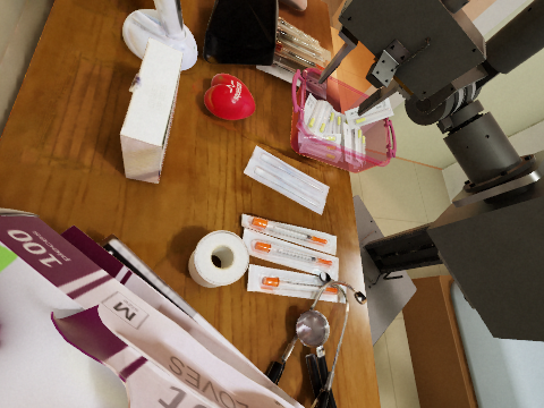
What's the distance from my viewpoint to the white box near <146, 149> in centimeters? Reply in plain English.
It's roughly 27.3 cm from the lens.
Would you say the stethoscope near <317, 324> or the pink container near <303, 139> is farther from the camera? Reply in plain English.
Looks like the pink container.
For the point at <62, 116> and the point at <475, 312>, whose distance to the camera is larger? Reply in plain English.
The farther one is the point at <475, 312>.
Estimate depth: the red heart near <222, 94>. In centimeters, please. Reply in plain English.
38.0 cm.
